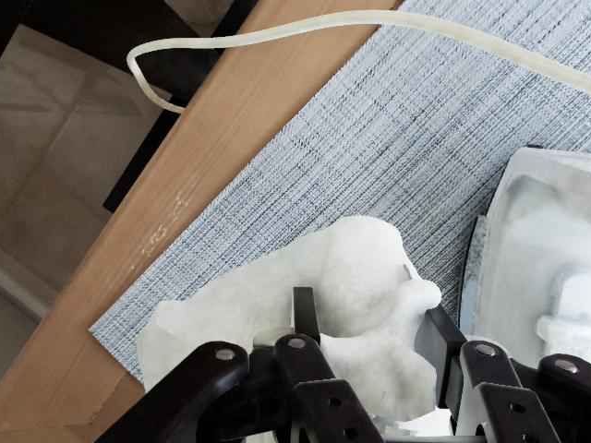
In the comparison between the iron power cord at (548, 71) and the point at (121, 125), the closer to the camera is the iron power cord at (548, 71).
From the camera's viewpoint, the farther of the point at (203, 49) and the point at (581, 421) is the point at (203, 49).
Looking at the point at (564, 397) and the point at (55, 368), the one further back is the point at (55, 368).
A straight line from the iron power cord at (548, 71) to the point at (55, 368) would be forty-one centimetres long.
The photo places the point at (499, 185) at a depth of thirty-two centimetres.
